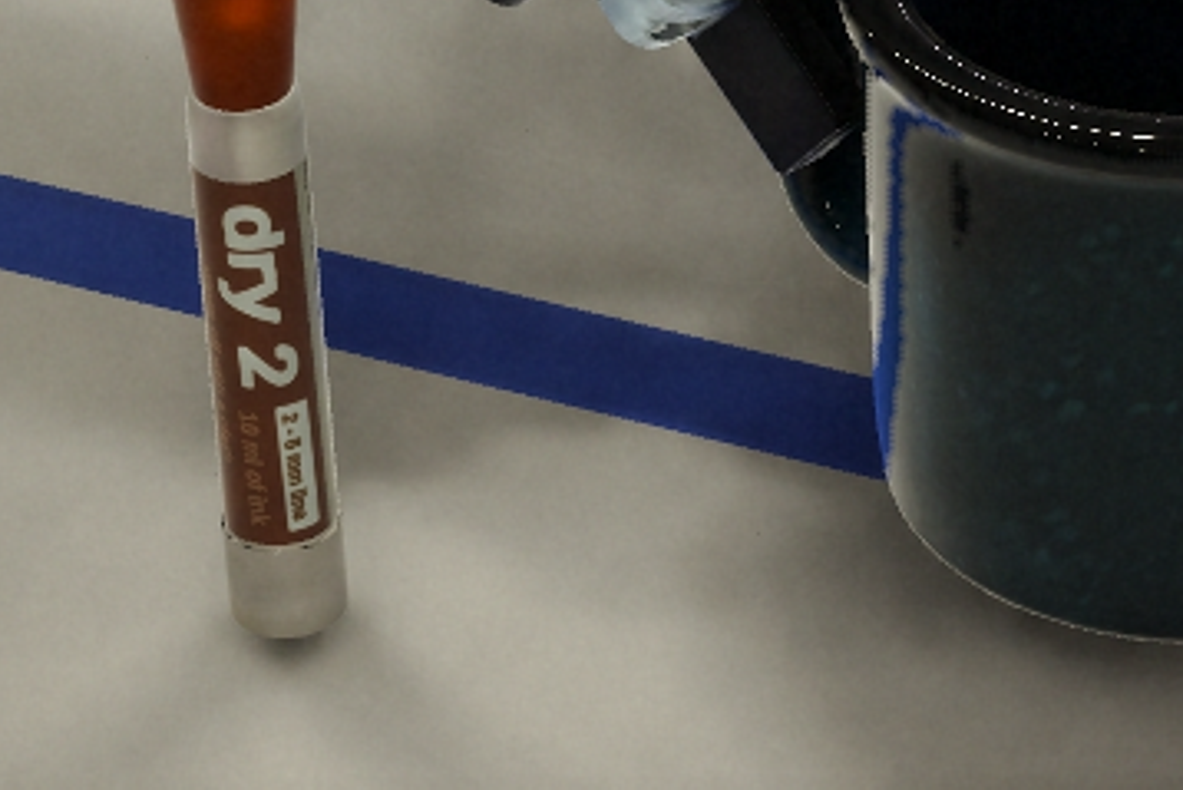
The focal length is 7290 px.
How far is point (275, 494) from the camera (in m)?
1.06
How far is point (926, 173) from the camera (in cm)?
103.8
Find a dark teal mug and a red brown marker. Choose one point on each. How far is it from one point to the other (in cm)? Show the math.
Dark teal mug: pixel (1118, 418), depth ≈ 103.9 cm
Red brown marker: pixel (285, 494), depth ≈ 106.2 cm
Difference in the image plane ≈ 12.0 cm
Depth difference = 106.2 - 103.9 = 2.3 cm
Distance = √(difference in the image plane² + depth difference²) = √(12.0² + 2.3²) = 12.2 cm
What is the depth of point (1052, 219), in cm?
102.4
